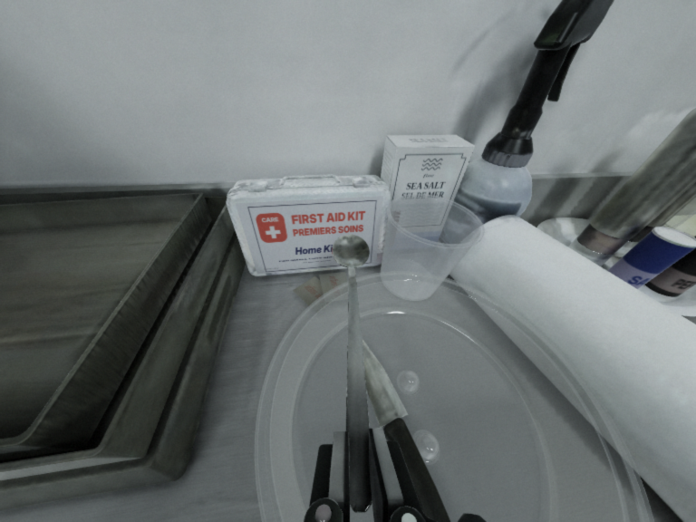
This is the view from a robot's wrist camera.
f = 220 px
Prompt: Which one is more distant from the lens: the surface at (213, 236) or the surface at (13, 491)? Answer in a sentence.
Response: The surface at (213, 236) is further.

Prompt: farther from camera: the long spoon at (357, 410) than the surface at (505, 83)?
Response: Nope

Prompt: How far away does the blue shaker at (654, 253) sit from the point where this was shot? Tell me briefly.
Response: About 0.288m.

